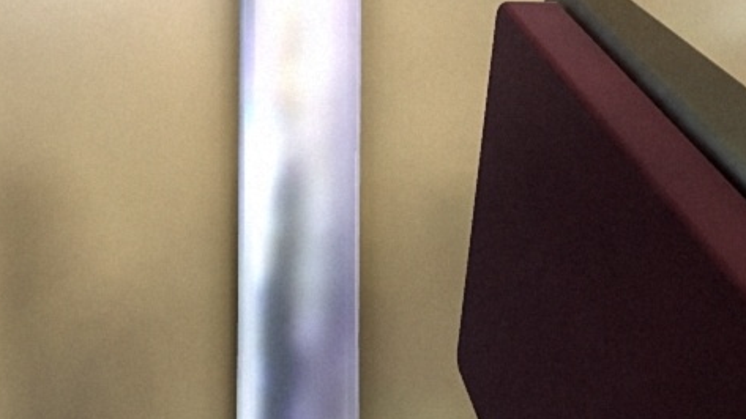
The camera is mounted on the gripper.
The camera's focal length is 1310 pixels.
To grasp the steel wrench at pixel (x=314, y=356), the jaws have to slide right.
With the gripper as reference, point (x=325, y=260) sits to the right.
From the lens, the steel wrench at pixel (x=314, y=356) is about 14.6cm away.
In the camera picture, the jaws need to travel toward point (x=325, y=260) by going down.
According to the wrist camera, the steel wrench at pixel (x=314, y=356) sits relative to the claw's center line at 4.8cm down.
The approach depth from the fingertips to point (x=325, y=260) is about 6.0cm.
